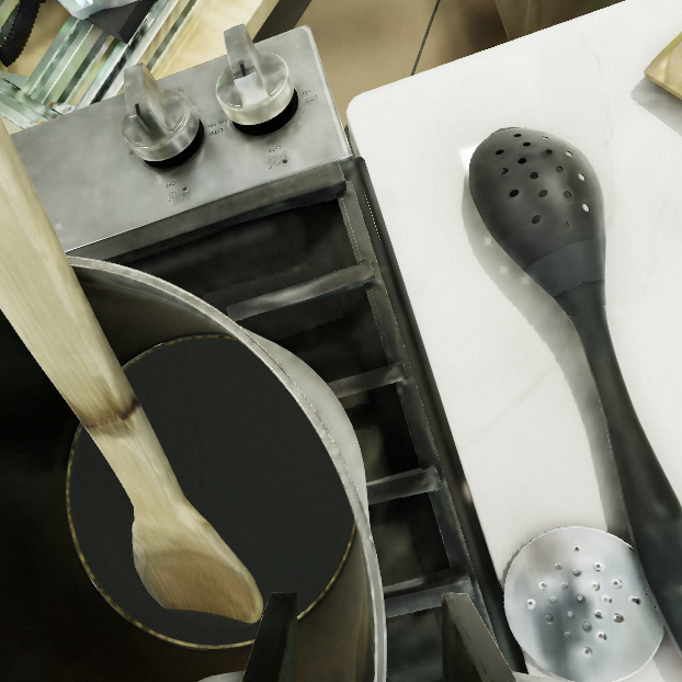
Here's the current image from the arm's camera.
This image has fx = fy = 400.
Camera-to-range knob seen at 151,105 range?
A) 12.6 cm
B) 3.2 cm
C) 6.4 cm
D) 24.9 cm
D)
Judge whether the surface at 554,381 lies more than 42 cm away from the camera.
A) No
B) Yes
A)
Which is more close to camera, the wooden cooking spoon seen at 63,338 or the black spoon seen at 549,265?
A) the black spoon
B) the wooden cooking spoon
B)
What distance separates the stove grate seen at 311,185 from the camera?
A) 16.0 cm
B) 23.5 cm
B)
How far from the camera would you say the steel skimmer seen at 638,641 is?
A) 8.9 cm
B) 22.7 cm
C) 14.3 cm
B)
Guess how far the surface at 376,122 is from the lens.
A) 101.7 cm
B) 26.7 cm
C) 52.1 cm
B)
